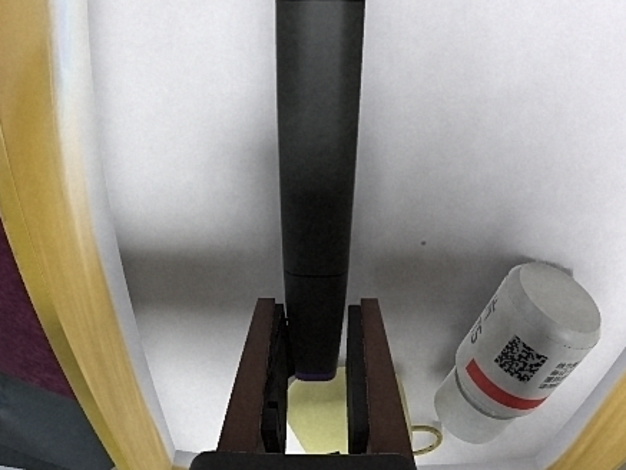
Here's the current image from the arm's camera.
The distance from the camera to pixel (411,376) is 6.8 inches.
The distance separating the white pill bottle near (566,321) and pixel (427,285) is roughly 1.9 inches.
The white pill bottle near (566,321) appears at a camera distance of 4.4 inches.
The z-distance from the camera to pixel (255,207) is 5.1 inches.
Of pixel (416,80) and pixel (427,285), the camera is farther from pixel (427,285).
